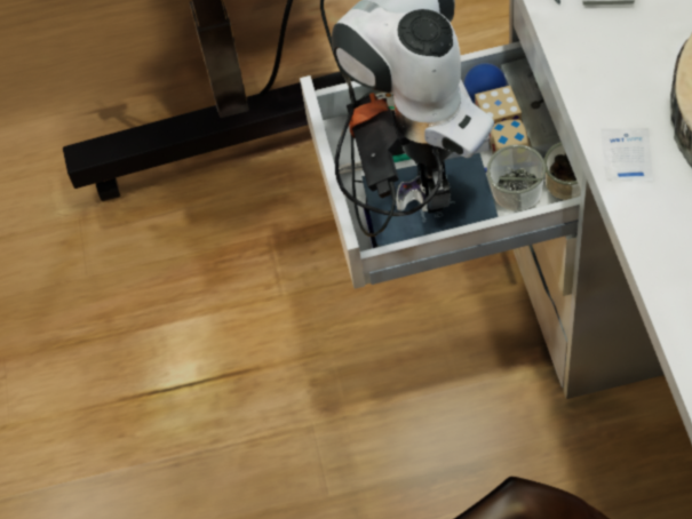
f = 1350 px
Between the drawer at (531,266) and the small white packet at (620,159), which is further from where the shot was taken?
Farther: the drawer
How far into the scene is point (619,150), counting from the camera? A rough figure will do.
The depth is 1.7 m.
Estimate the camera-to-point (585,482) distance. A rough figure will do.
It's about 2.3 m away.
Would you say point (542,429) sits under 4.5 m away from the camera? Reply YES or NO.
YES.
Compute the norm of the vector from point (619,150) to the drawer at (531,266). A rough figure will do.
It's about 0.7 m.
